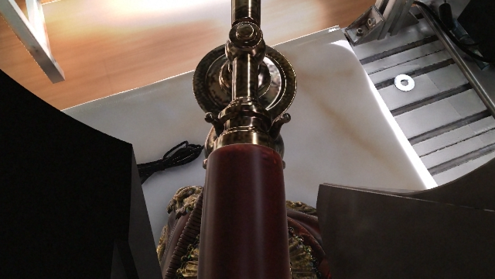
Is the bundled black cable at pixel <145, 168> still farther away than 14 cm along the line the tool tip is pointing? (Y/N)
Y
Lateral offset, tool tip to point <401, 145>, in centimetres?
Right by 18.2 cm
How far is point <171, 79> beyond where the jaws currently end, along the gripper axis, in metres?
About 0.332 m
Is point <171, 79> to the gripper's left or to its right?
Left
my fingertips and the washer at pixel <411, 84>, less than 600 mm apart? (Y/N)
Y
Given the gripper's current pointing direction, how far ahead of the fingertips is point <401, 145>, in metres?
About 0.249 m
